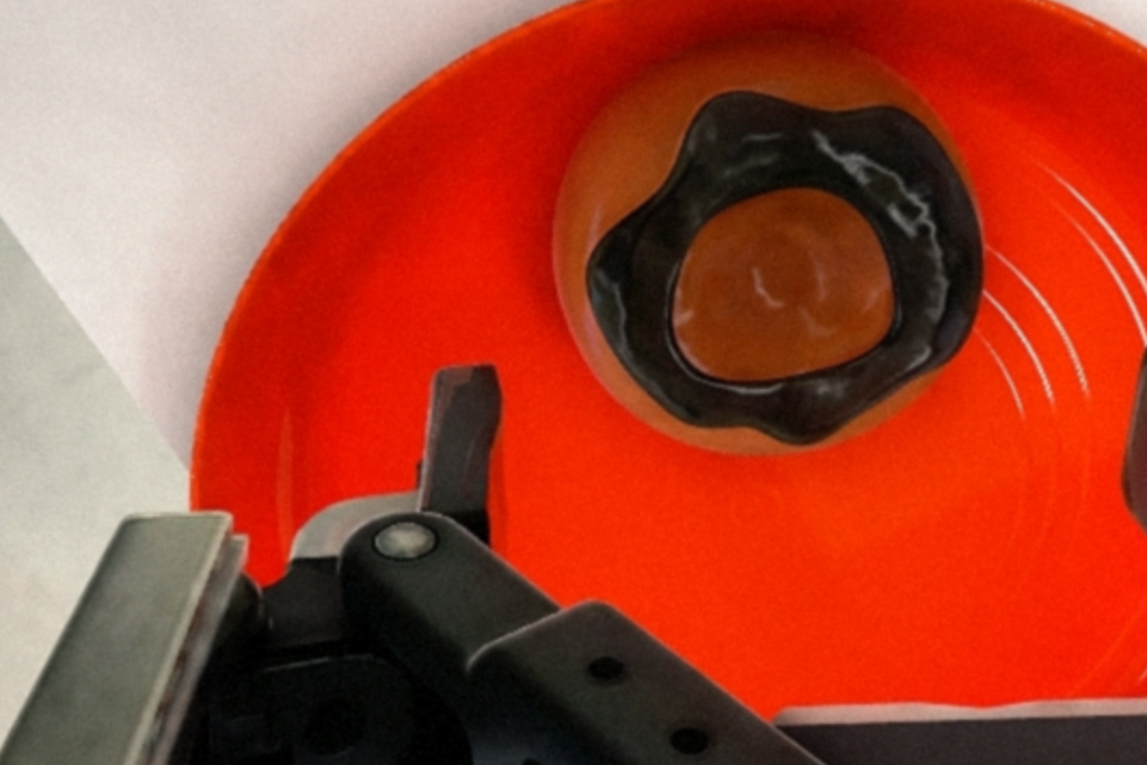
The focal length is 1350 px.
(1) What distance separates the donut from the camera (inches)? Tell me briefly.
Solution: The donut has a depth from the camera of 6.9 inches.
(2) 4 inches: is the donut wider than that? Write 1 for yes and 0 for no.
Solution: 0
